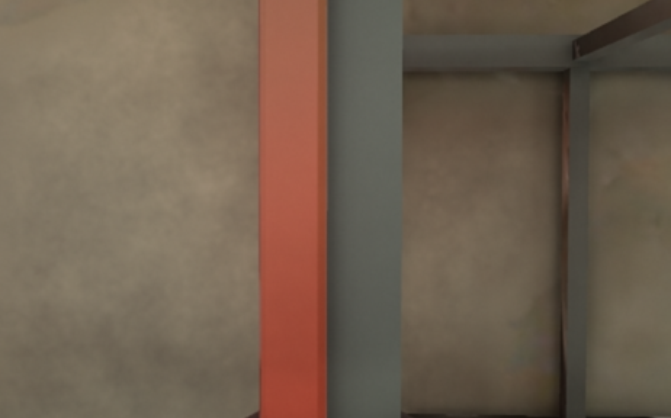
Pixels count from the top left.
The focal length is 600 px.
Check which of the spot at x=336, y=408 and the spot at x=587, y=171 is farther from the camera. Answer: The spot at x=587, y=171
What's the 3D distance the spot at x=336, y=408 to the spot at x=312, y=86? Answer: 7.8 centimetres
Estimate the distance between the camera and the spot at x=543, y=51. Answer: 48.2 centimetres
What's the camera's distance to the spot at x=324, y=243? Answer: 14.3 centimetres
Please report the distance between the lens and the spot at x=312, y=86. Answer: 13.9 centimetres
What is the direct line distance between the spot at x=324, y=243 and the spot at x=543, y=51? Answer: 40.3 centimetres
